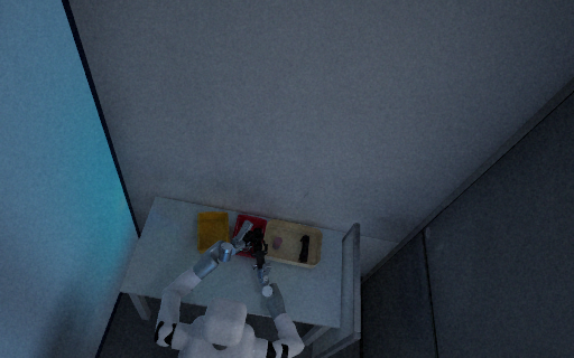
Input: By how much does the camera's distance to the spot at pixel [368, 204] exceed its distance to the spot at pixel [510, 276]? Give it in metres. Number only.
Output: 0.70
Input: What is the depth value of the black garbage bag roll @ [306, 241]? Give it in metres. Number only.
Output: 2.27
Input: Compare the spot at pixel [247, 260] with the spot at pixel [480, 144]: which one is closer to the camera?
Output: spot at pixel [480, 144]
Input: Next: depth of the spot at pixel [147, 352] minus depth of the spot at pixel [463, 279]. Give it in metres. Number only.
Output: 0.77
Input: Given 2.8 m, is the spot at pixel [484, 156] nearer the camera than that? Answer yes or no.
Output: yes
